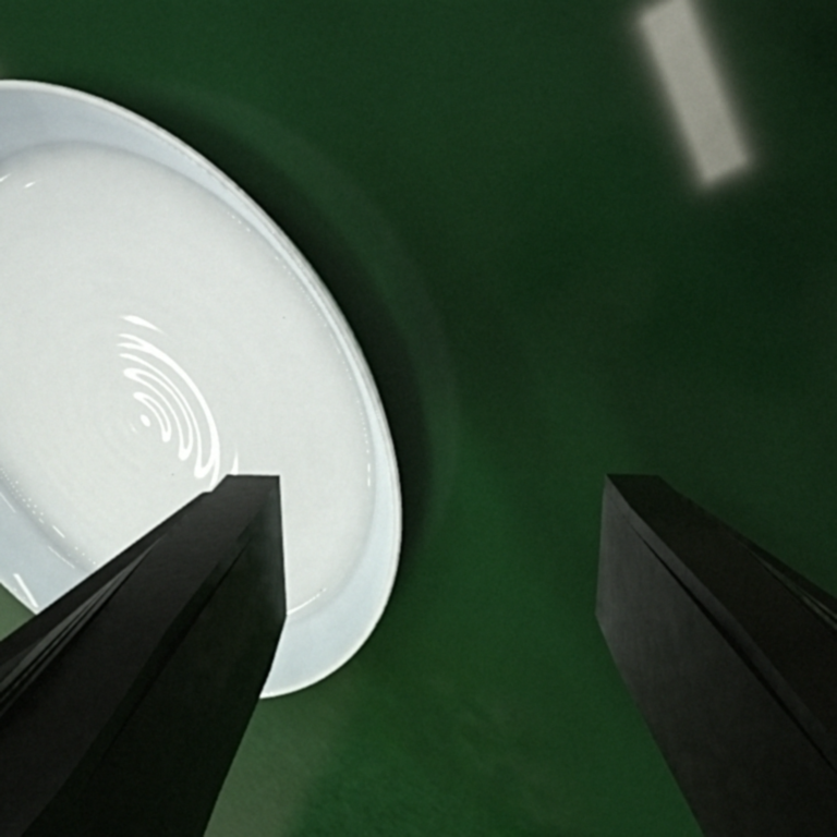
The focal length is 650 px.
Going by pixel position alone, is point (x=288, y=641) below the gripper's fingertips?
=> yes
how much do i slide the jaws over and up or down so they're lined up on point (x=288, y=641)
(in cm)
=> 4.3 cm left; 7.6 cm down
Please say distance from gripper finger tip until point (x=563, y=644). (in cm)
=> 9.9 cm
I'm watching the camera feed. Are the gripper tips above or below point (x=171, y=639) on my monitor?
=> above
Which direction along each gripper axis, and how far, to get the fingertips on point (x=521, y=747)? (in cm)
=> 2.8 cm right; 10.6 cm down; 8.0 cm forward
